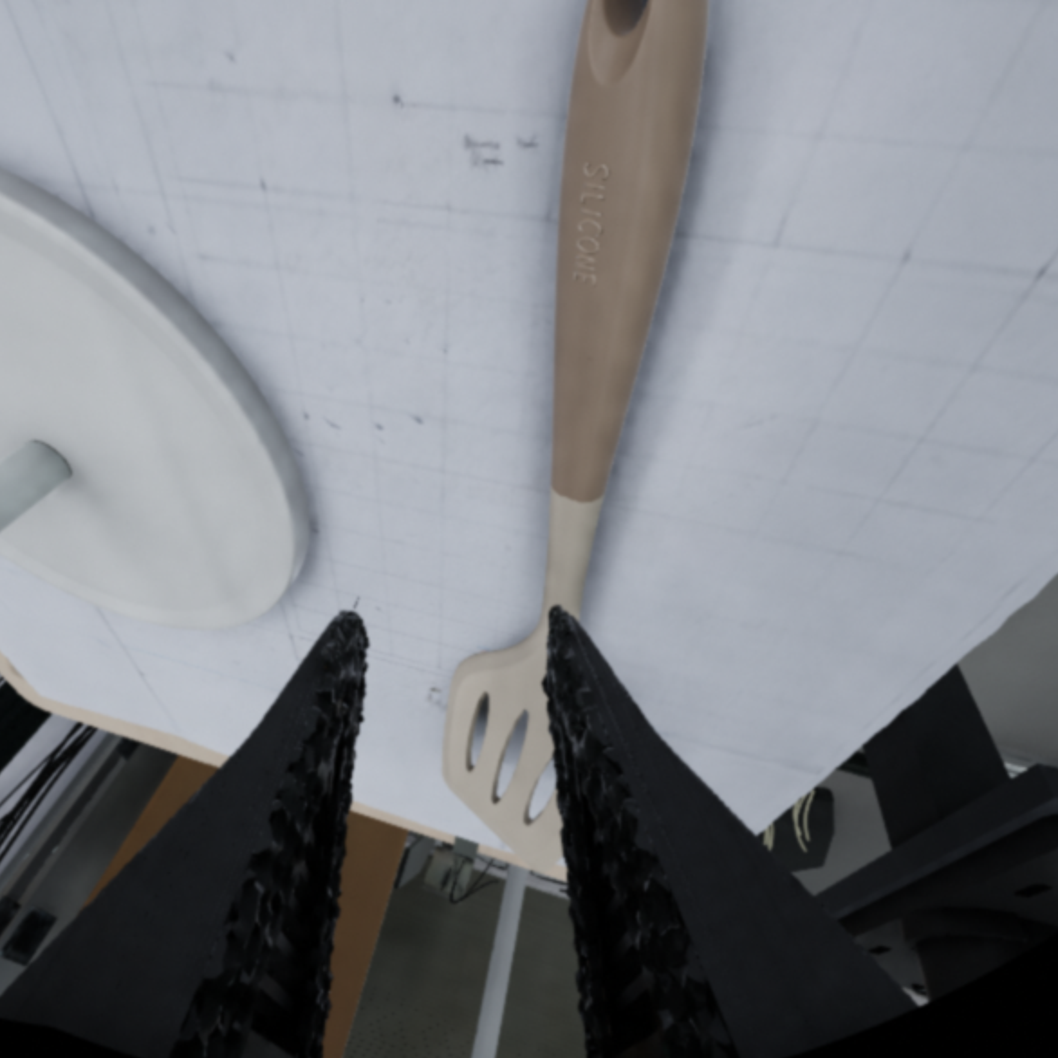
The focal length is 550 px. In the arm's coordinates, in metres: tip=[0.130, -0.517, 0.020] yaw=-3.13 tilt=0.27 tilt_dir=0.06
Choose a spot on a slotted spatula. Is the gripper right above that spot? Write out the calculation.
Slotted spatula: pixel (650, 136)
Spot straight below the gripper: (517, 437)
Gap right in the picture ≈ 0.021 m
Gap up in the picture ≈ 0.079 m
Picture right, in the arm's axes = (cos(yaw), sin(yaw)) = (cos(-3.13), sin(-3.13)) = (-1.000, -0.012)
Picture up, in the arm's axes = (-sin(yaw), cos(yaw)) = (0.012, -1.000)
Move = gap right * picture right + gap up * picture up = 0.021 * (-1.000, -0.012) + 0.079 * (0.012, -1.000) = (-0.020, -0.079) m
Goal = tip + move = (0.130, -0.517) + (-0.020, -0.079) = (0.110, -0.596) m
Distance to move = sqrt((-0.020)^2 + (-0.079)^2) = 0.081 m
Lined up (within 0.02 m)? 0.081 >= 0.02, so no
